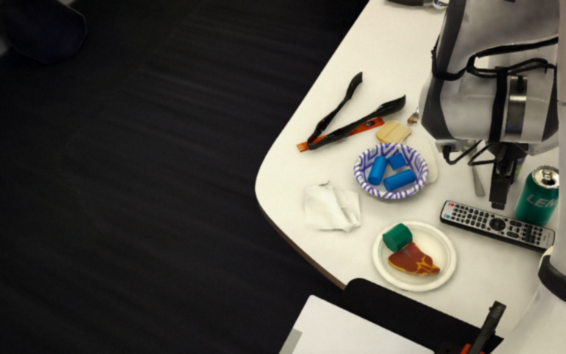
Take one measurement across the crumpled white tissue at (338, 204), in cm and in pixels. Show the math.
True size ≈ 11.1 cm
Endpoints: (305, 206), (358, 204)
Size in pixels = √((358 - 305)² + (206 - 204)²) = 53 px
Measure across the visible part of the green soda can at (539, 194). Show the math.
True size ≈ 11.5 cm
Endpoints: (529, 223), (551, 166)
Size in pixels = √((551 - 529)² + (223 - 166)²) = 61 px
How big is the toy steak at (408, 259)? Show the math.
True size ≈ 7.2 cm
Endpoints: (398, 250), (427, 276)
Size in pixels = √((427 - 398)² + (276 - 250)²) = 39 px
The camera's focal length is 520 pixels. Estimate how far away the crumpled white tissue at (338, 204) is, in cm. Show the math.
Depth = focal length × true size / size in pixels = 520 × 11.1 / 53 = 108.9 cm
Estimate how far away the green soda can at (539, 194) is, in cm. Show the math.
Depth = focal length × true size / size in pixels = 520 × 11.5 / 61 = 98.0 cm
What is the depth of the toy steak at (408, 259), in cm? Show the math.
Depth = focal length × true size / size in pixels = 520 × 7.2 / 39 = 96.0 cm
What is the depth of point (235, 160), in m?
2.227
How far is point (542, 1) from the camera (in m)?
0.449
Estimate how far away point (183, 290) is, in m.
1.843
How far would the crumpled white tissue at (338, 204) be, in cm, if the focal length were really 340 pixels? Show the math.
Depth = focal length × true size / size in pixels = 340 × 11.1 / 53 = 71.2 cm
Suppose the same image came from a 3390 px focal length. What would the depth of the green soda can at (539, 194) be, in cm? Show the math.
Depth = focal length × true size / size in pixels = 3390 × 11.5 / 61 = 639.1 cm
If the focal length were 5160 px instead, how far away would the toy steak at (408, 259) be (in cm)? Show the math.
Depth = focal length × true size / size in pixels = 5160 × 7.2 / 39 = 952.6 cm
